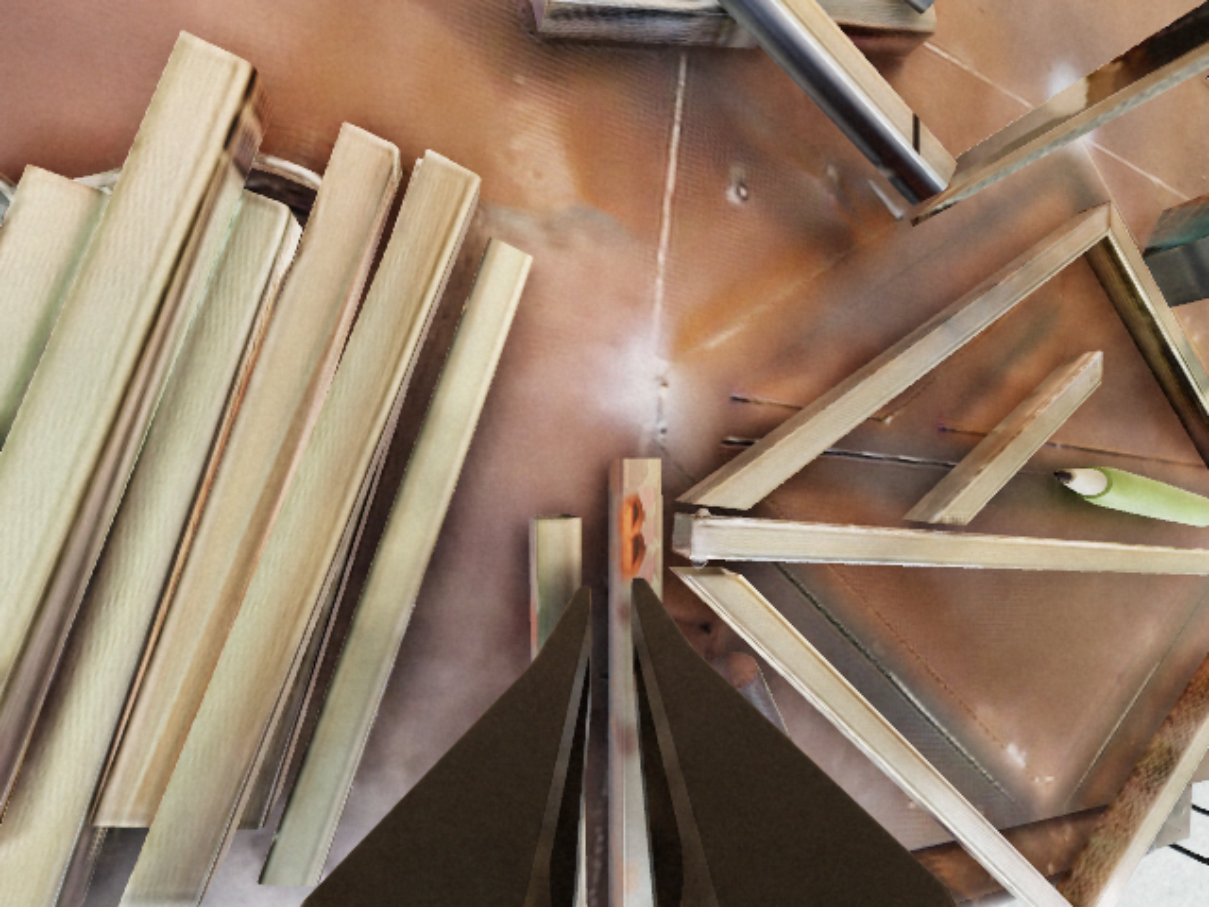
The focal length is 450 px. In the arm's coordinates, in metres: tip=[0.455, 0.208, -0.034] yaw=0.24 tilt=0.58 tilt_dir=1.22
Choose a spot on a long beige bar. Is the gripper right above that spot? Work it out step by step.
Long beige bar: at (427, 473)
Spot straight below the gripper: (585, 579)
Gap right in the picture: about -0.043 m
Gap up in the picture: about 0.032 m
Picture right, in the arm's axes = (cos(yaw), sin(yaw)) = (cos(0.24), sin(0.24)) = (0.971, 0.238)
Picture up, in the arm's axes = (-sin(yaw), cos(yaw)) = (-0.238, 0.971)
Move = gap right * picture right + gap up * picture up = -0.043 * (0.971, 0.238) + 0.032 * (-0.238, 0.971) = (-0.049, 0.021) m
Goal = tip + move = (0.455, 0.208) + (-0.049, 0.021) = (0.406, 0.229) m
Length of the move = sqrt((-0.049)^2 + 0.021^2) = 0.053 m
Lined up (within 0.02 m)? 0.053 >= 0.02, so no
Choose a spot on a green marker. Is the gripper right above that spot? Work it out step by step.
Green marker: at (1098, 480)
Spot straight below the gripper: (585, 579)
Gap right in the picture: about 0.226 m
Gap up in the picture: about 0.026 m
Picture right, in the arm's axes = (cos(yaw), sin(yaw)) = (cos(0.24), sin(0.24)) = (0.971, 0.238)
Picture up, in the arm's axes = (-sin(yaw), cos(yaw)) = (-0.238, 0.971)
Move = gap right * picture right + gap up * picture up = 0.226 * (0.971, 0.238) + 0.026 * (-0.238, 0.971) = (0.213, 0.079) m
Goal = tip + move = (0.455, 0.208) + (0.213, 0.079) = (0.668, 0.287) m
Length of the move = sqrt(0.213^2 + 0.079^2) = 0.227 m
Lined up (within 0.02 m)? 0.227 >= 0.02, so no
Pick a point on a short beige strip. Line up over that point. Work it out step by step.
Short beige strip: at (977, 463)
Spot straight below the gripper: (585, 579)
Gap right in the picture: about 0.157 m
Gap up in the picture: about 0.034 m
Picture right, in the arm's axes = (cos(yaw), sin(yaw)) = (cos(0.24), sin(0.24)) = (0.971, 0.238)
Picture up, in the arm's axes = (-sin(yaw), cos(yaw)) = (-0.238, 0.971)
Move = gap right * picture right + gap up * picture up = 0.157 * (0.971, 0.238) + 0.034 * (-0.238, 0.971) = (0.144, 0.070) m
Goal = tip + move = (0.455, 0.208) + (0.144, 0.070) = (0.599, 0.278) m
Length of the move = sqrt(0.144^2 + 0.070^2) = 0.160 m
Already lined up (within 0.02 m)? 0.160 >= 0.02, so no
